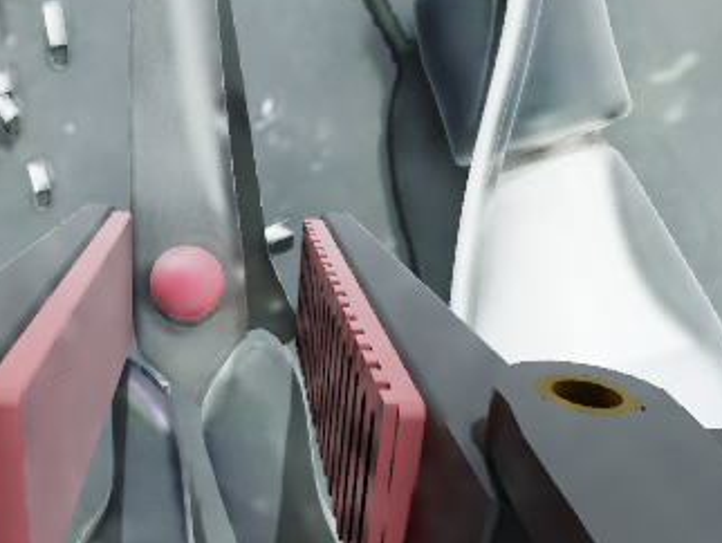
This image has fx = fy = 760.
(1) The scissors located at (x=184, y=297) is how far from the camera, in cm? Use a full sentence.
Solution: Relative to the camera, the scissors located at (x=184, y=297) sits at a depth of 11.8 cm.
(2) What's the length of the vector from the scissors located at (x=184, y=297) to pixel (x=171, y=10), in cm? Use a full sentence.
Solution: The estimated distance from pixel (x=171, y=10) to the scissors located at (x=184, y=297) is 4.2 cm.
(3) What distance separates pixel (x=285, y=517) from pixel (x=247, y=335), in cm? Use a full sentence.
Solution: The estimated distance from pixel (x=247, y=335) to pixel (x=285, y=517) is 3.2 cm.
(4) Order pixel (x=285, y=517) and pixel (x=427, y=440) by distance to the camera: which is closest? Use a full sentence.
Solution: Between pixel (x=427, y=440) and pixel (x=285, y=517), the nearer to the camera turns out to be pixel (x=427, y=440).
